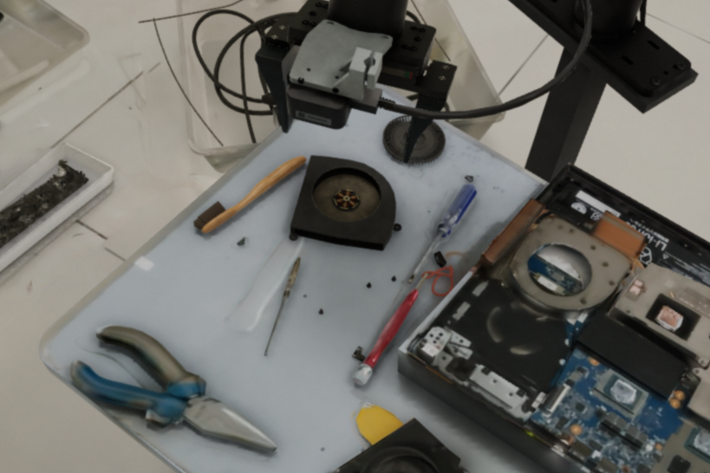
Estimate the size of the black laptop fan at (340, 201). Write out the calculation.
Physical size ≈ 8.5 cm
Edge pixels: (299, 197), (396, 208)
Size in pixels = √((396 - 299)² + (208 - 197)²) = 98 px
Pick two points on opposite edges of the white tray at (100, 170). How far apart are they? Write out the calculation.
Physical size ≈ 7.8 cm
Edge pixels: (0, 191), (39, 239)
Size in pixels = √((39 - 0)² + (239 - 191)²) = 62 px
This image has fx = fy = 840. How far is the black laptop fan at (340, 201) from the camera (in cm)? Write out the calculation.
Distance = focal length × physical size / size in pixels = 840 × 8.5 / 98 = 72.9 cm
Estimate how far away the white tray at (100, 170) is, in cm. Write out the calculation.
Distance = focal length × physical size / size in pixels = 840 × 7.8 / 62 = 105.7 cm
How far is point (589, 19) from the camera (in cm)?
58.3
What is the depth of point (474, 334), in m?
0.657
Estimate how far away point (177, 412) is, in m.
0.616
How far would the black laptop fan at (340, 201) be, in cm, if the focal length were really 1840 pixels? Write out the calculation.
Distance = focal length × physical size / size in pixels = 1840 × 8.5 / 98 = 159.6 cm
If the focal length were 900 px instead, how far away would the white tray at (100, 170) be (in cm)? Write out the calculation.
Distance = focal length × physical size / size in pixels = 900 × 7.8 / 62 = 113.2 cm
